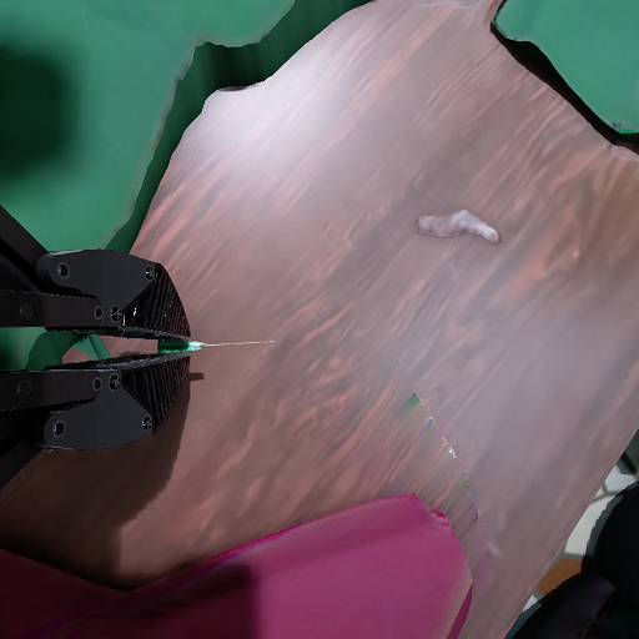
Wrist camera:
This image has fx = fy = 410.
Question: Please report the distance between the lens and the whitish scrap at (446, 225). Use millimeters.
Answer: 260

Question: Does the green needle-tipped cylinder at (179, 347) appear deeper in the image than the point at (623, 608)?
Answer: No.

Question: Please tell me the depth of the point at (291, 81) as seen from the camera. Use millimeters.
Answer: 240

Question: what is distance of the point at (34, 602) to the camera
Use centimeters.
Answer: 19.9

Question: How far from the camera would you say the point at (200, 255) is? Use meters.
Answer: 0.230

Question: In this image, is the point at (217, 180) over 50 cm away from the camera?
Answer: No.

